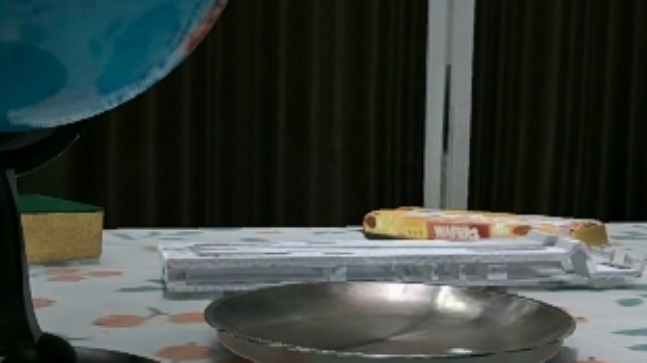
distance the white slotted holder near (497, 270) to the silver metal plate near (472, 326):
11.4cm
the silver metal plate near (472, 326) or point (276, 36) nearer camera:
The silver metal plate near (472, 326)
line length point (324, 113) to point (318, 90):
2.5cm
